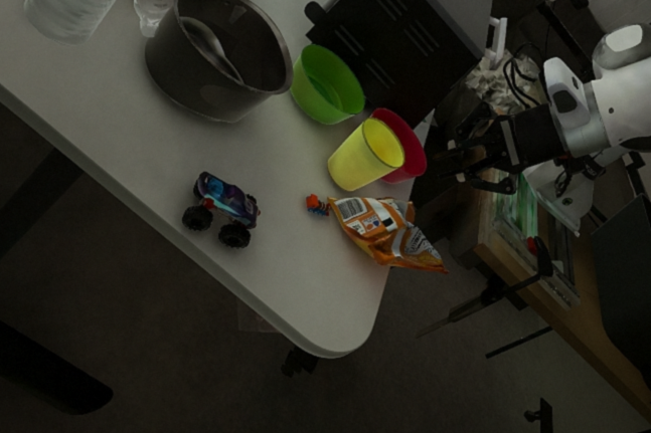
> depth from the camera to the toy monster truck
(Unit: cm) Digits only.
53.6
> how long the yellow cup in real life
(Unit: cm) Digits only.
10.5
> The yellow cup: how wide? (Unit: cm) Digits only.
6.6
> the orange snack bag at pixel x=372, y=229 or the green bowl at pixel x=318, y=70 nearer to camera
orange snack bag
